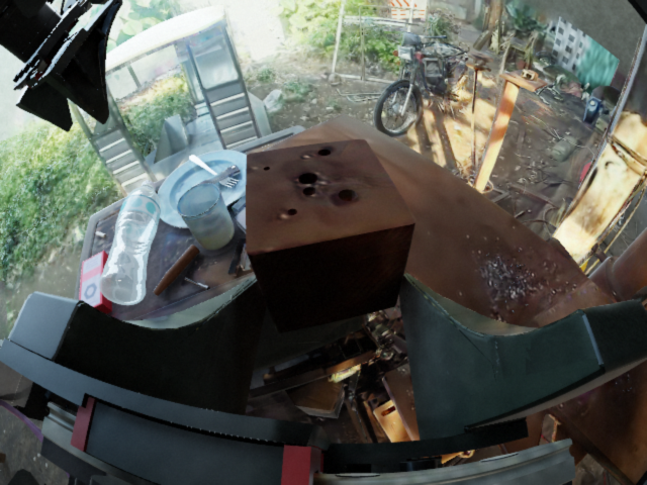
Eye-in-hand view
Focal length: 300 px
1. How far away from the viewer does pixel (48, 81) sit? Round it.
14 centimetres
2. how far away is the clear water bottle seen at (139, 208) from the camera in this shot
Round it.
43 centimetres
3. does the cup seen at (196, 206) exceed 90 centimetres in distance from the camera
No
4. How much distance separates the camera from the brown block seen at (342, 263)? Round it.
12 centimetres
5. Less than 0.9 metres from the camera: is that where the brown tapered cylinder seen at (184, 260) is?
Yes
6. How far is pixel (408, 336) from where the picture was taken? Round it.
13 centimetres
